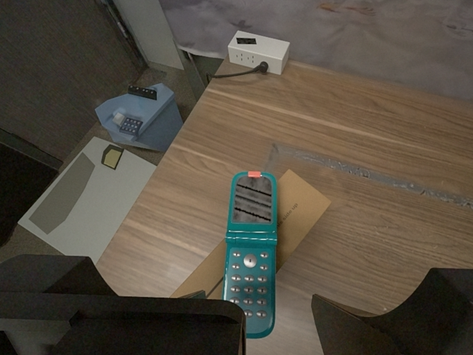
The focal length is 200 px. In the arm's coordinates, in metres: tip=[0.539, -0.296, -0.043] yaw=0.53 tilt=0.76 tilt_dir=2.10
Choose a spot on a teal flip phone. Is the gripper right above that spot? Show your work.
Teal flip phone: pixel (247, 199)
Spot straight below the gripper: (258, 290)
Offset right in the picture ~ -0.015 m
Offset up in the picture ~ 0.084 m
Picture right, in the arm's axes = (cos(yaw), sin(yaw)) = (cos(0.53), sin(0.53)) = (0.863, 0.506)
Picture up, in the arm's axes = (-sin(yaw), cos(yaw)) = (-0.506, 0.863)
Move = offset right * picture right + offset up * picture up = -0.015 * (0.863, 0.506) + 0.084 * (-0.506, 0.863) = (-0.055, 0.065) m
Target = tip + move = (0.539, -0.296) + (-0.055, 0.065) = (0.484, -0.231) m
Length of the move = sqrt((-0.055)**2 + 0.065**2) = 0.085 m
Lined up (within 0.02 m)? 0.085 >= 0.02, so no
